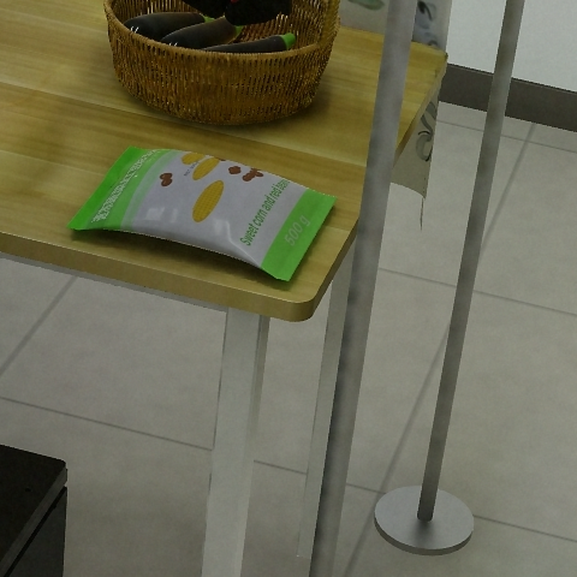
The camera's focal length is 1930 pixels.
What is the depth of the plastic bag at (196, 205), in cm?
188.6
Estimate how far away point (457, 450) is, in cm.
286.2
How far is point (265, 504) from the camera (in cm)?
268.6
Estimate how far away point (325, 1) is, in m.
2.127
